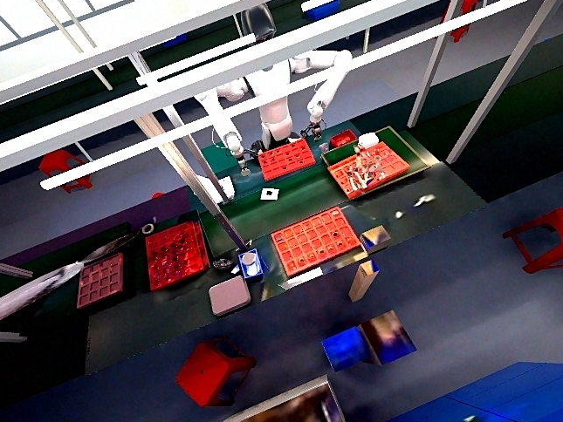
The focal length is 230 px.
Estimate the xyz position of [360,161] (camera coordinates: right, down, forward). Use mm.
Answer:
(538, -329, 1598)

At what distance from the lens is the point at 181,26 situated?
0.87 metres

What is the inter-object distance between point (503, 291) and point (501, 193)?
0.90m

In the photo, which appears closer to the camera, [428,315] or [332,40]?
[332,40]

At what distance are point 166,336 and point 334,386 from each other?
1233 millimetres

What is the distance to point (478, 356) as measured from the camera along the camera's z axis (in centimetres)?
157.3

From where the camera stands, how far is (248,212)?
1.65 metres

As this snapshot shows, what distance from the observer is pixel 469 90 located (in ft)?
6.33

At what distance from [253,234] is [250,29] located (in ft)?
3.71

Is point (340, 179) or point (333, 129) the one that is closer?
point (340, 179)

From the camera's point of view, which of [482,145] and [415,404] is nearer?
[415,404]

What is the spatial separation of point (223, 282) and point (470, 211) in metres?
1.54

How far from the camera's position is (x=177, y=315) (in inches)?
52.47

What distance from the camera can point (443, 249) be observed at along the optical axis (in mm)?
2009

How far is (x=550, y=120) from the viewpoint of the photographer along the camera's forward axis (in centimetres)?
164.4

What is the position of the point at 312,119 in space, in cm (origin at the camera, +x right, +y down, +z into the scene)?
(21.2, -63.6, 165.9)

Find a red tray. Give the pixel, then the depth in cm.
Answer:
[176,244], 147.8 cm

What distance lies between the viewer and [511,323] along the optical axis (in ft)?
5.40
